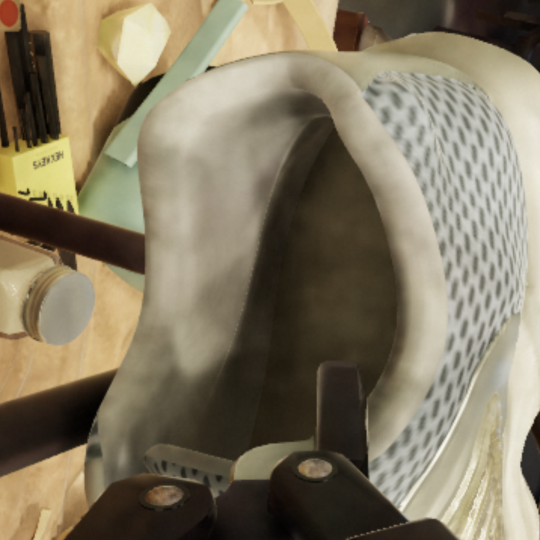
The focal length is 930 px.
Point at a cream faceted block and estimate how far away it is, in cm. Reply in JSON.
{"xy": [138, 42], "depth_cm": 60.3}
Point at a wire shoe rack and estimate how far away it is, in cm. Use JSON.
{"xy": [11, 439], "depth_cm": 18.4}
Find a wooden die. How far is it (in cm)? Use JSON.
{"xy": [2, 8], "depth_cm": 51.0}
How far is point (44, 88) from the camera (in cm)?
56.4
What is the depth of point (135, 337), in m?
0.205
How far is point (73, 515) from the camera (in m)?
0.738
